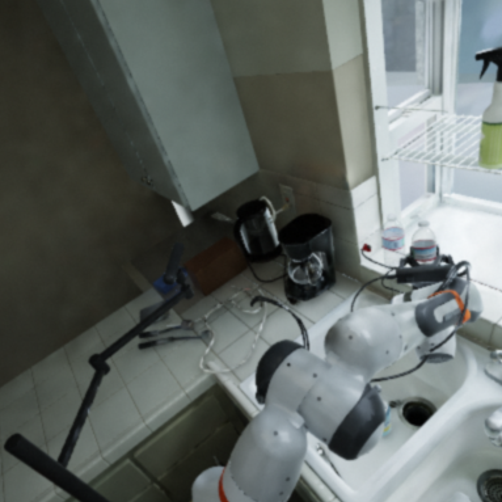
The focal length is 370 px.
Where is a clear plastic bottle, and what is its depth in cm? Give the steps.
Pixel: (424, 252)
Edge pixels: (424, 226), (424, 263)
Apparent size = 263 - 226 = 37 px
Real size ≈ 9.9 cm
Depth = focal length · real size / apparent size = 370 · 9.9 / 37 = 99.0 cm
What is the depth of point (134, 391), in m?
1.277
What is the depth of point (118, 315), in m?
1.652
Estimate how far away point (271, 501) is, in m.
0.545
